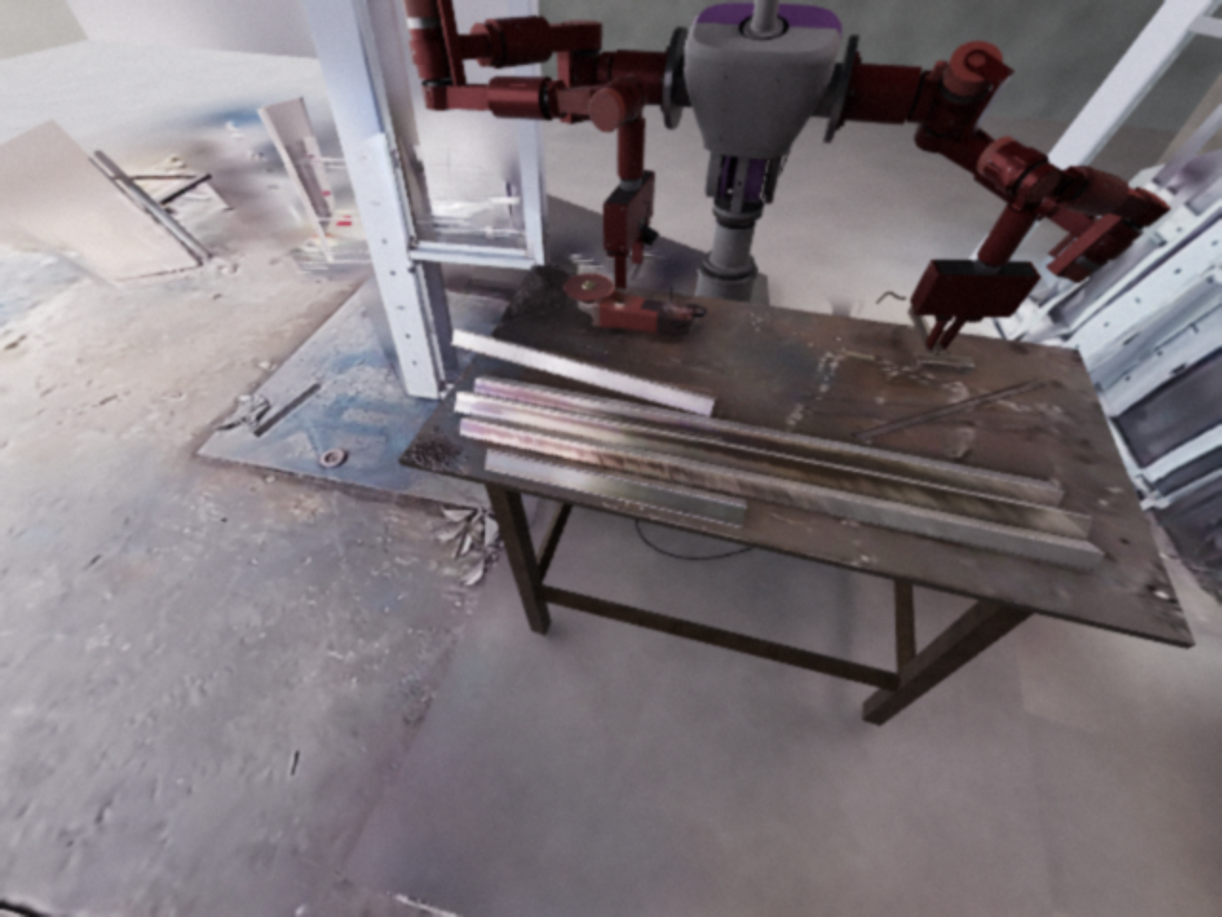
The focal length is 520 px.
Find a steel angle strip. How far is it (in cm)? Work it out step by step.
Position in the image: (768, 461)
Edge pixels: (456, 401), (1089, 528)
Span in pixels = sqrt((1089 - 456)^2 + (528 - 401)^2) = 646 px
Physical span ≈ 102.6 cm
Distance from the camera = focal length * physical span / span in pixels = 520 * 102.6 / 646 = 82.6 cm
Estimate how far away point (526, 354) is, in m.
1.059
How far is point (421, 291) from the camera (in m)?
1.887
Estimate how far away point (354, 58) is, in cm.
144.1
